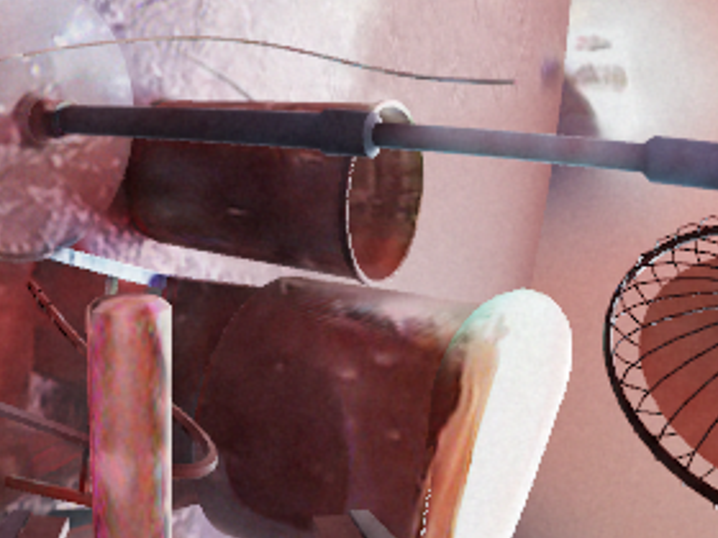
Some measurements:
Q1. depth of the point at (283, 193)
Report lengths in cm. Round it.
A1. ~114 cm

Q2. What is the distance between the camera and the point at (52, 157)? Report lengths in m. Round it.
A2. ~1.04 m

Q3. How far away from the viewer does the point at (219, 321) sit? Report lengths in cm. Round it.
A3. ~112 cm

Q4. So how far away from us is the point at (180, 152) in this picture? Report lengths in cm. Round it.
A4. ~123 cm

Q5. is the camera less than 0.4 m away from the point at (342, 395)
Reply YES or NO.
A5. NO

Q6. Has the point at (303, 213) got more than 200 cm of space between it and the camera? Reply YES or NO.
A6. NO

